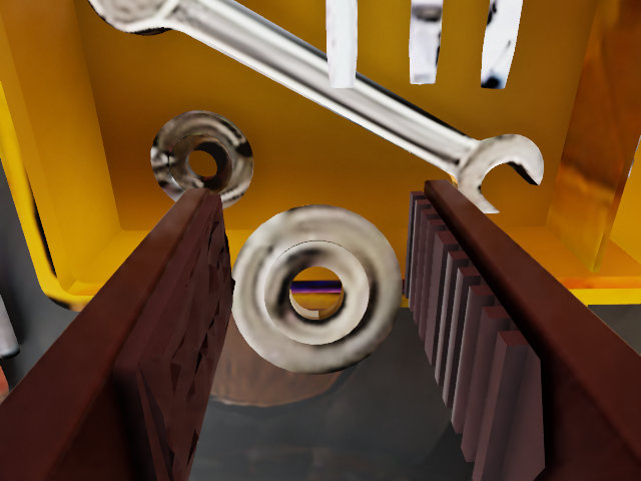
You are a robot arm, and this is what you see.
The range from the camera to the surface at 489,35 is one hundred twenty-three millimetres.
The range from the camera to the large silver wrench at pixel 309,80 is one hundred twenty-eight millimetres.
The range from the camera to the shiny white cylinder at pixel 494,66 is one hundred twenty-five millimetres.
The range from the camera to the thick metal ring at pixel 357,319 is eighty-two millimetres.
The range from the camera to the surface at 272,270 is eighty-one millimetres.
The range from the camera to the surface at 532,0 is one hundred twenty-four millimetres.
